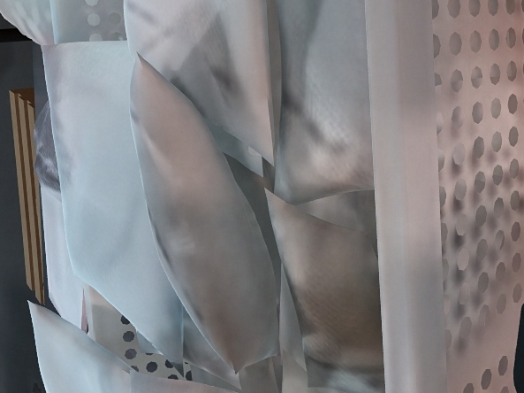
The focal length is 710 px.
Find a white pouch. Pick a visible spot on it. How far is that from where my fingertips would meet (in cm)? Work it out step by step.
Where the fingertips would meet: at (245, 339), depth ≈ 10.9 cm
White pouch: at (230, 308), depth ≈ 26.2 cm
Ahead = object depth - fingertip depth = 26.2 - 10.9 = 15.3 cm
Right of the fingertips ≈ -0.6 cm
Down from the fingertips ≈ 3.2 cm
Straight-line distance = √(ahead² + right² + down²) = √(15.3² + (-0.6)² + 3.2²) = 15.6 cm
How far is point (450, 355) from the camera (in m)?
0.231
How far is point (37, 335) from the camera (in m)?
0.404
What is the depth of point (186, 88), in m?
0.286
